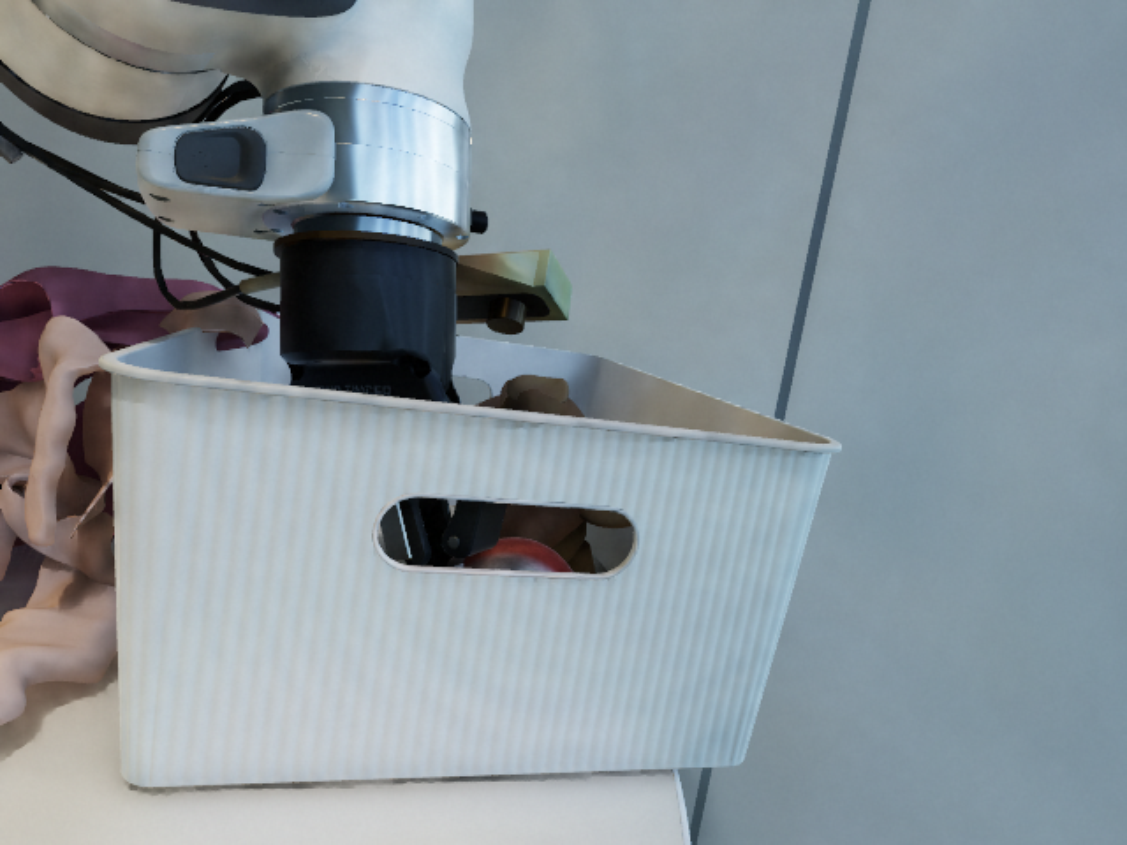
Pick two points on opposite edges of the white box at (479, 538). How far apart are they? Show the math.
Physical size: about 26.6 cm
Edge pixels: (114, 552), (809, 527)
Apparent size = sqrt((809 - 114)^2 + (552 - 527)^2) = 695 px
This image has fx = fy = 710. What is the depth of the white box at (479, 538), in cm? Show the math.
Depth = focal length * physical size / apparent size = 710 * 26.6 / 695 = 27.2 cm
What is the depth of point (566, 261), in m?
0.854
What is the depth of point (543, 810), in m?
0.287
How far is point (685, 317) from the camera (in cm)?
80.3
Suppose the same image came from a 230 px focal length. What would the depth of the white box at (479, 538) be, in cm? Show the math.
Depth = focal length * physical size / apparent size = 230 * 26.6 / 695 = 8.8 cm
